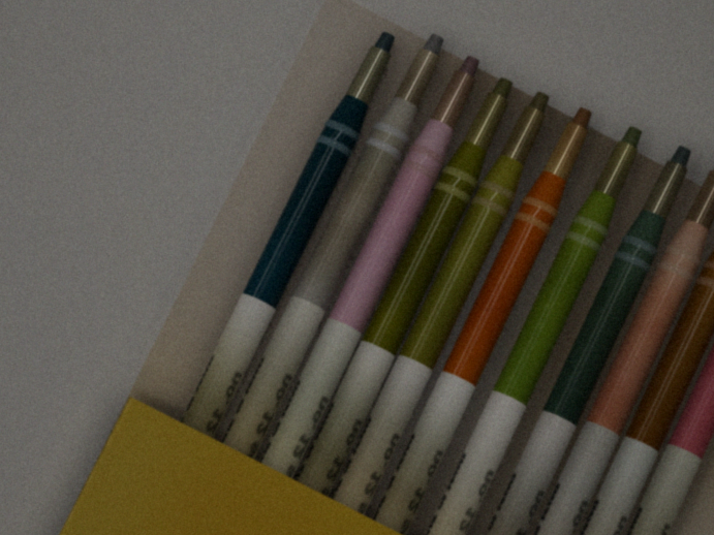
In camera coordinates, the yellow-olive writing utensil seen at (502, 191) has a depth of 57.9 cm.
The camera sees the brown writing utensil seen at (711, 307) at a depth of 57.6 cm.
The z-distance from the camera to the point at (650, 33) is 59.2 cm.
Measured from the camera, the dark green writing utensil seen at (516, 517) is 56.9 cm away.
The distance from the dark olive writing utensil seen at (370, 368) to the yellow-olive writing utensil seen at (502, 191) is 4.3 cm.
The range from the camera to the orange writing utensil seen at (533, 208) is 57.9 cm.
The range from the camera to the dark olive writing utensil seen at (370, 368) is 57.3 cm.
